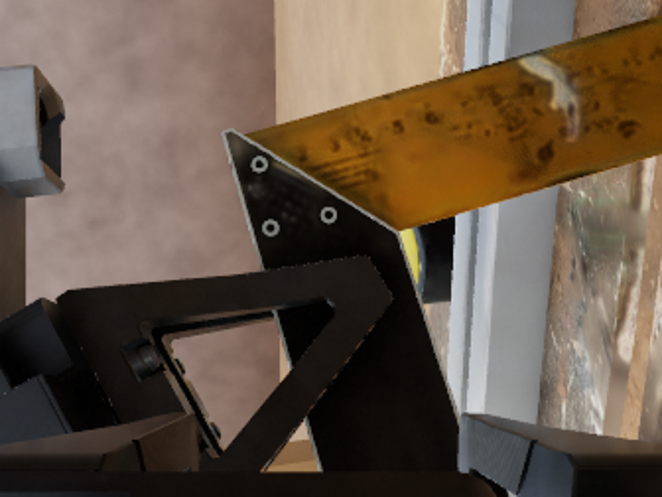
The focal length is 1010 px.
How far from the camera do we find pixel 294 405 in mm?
252

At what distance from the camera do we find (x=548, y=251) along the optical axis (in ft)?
2.067

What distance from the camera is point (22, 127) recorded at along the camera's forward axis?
0.867 ft

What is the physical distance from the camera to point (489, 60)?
59.3 centimetres

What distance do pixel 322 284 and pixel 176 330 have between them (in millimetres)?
47

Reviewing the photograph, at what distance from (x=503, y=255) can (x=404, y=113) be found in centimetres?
35.3

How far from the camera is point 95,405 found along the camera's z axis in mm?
240

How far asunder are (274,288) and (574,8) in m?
0.373

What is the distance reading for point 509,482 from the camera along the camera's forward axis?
0.535ft

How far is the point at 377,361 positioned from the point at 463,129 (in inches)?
2.77

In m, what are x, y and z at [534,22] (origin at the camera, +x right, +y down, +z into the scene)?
(0.115, -0.127, 0.565)

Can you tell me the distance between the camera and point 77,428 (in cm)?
22.3

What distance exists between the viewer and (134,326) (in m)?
0.246

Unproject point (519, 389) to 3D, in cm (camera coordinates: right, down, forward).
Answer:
(12.3, 9.2, 66.9)

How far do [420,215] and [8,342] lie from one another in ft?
0.373

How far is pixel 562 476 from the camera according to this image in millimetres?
136

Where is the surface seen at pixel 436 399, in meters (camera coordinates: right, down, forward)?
(0.027, 0.039, 0.263)
